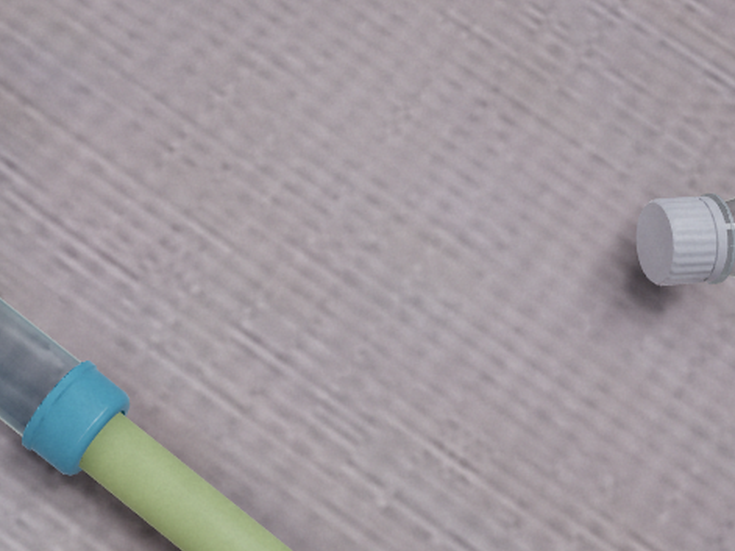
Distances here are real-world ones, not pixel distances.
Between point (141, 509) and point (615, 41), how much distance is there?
287mm

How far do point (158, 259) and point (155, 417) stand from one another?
6.0 cm

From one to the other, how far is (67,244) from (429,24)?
0.18 m

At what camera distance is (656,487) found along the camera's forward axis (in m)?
0.63

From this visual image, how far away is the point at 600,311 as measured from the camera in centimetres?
66.0

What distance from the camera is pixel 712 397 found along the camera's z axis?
65.4 cm

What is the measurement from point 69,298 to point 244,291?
6.2 cm

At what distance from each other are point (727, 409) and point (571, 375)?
0.190 feet

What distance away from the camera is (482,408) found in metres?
0.63

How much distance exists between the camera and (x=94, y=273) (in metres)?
0.62

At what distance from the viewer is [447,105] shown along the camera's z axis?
68.8 cm

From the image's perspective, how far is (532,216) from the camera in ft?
2.21

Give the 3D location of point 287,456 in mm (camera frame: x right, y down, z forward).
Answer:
(-27, 61, 603)

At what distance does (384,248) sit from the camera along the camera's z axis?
0.65 meters

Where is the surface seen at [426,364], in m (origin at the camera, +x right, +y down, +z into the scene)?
(0.021, 0.031, 0.632)

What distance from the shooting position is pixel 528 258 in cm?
66.4

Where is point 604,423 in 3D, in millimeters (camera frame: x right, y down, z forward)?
(83, 52, 638)
